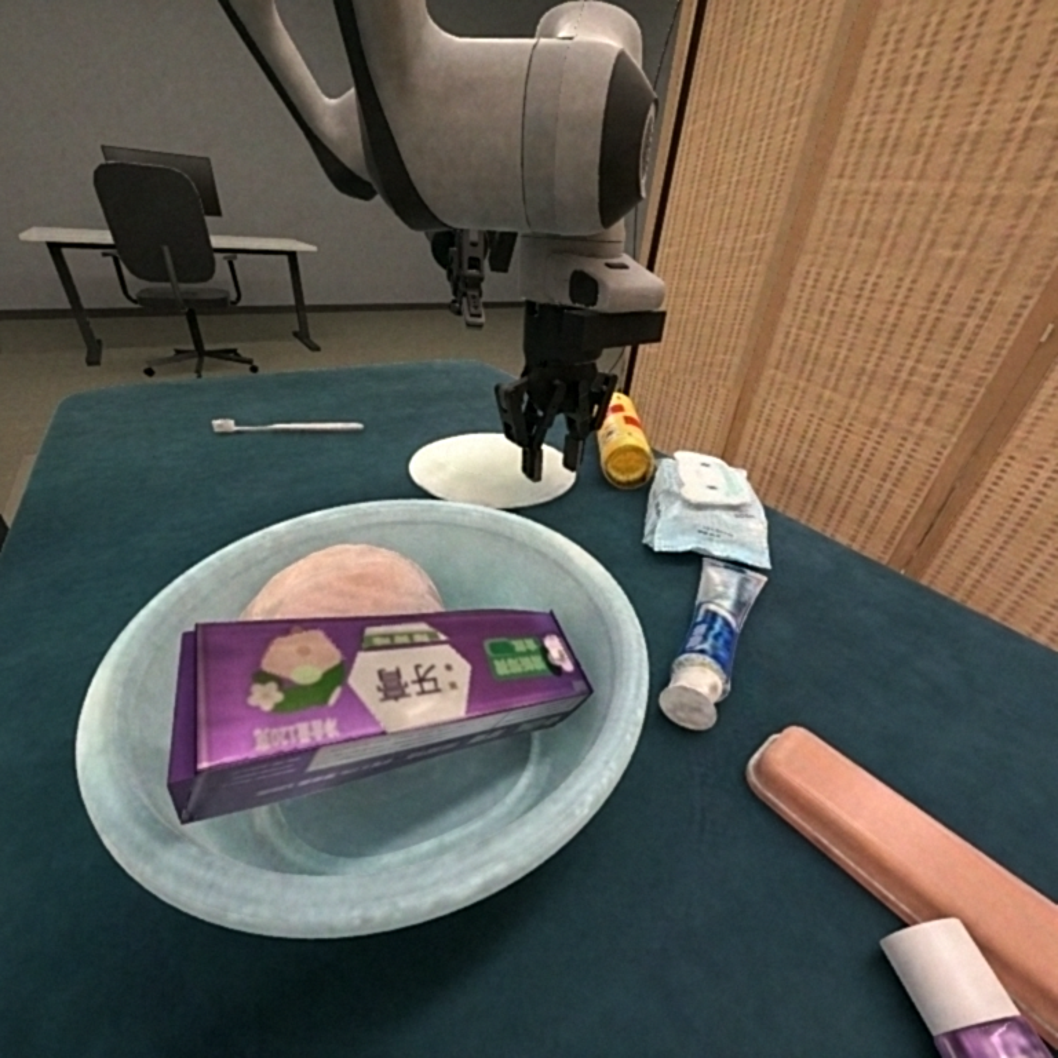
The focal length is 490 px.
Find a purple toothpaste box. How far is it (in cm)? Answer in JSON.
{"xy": [313, 712], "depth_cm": 18.1}
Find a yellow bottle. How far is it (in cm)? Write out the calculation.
Location: (620, 448)
Opposite edges: (599, 450), (643, 433)
Span in the image = √((643 − 599)² + (450 − 433)²) = 47 px
Actual span ≈ 5.7 cm
Distance = focal length × actual span / span in the image = 490 × 5.7 / 47 = 59.4 cm
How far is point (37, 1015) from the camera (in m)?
0.18
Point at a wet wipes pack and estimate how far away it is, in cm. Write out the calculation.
Location: (714, 522)
Opposite edges: (648, 497), (764, 515)
Span in the image = √((764 − 648)² + (515 − 497)²) = 117 px
Actual span ≈ 11.9 cm
Distance = focal length × actual span / span in the image = 490 × 11.9 / 117 = 49.8 cm
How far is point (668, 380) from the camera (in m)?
1.47
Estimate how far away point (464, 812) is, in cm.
25.4
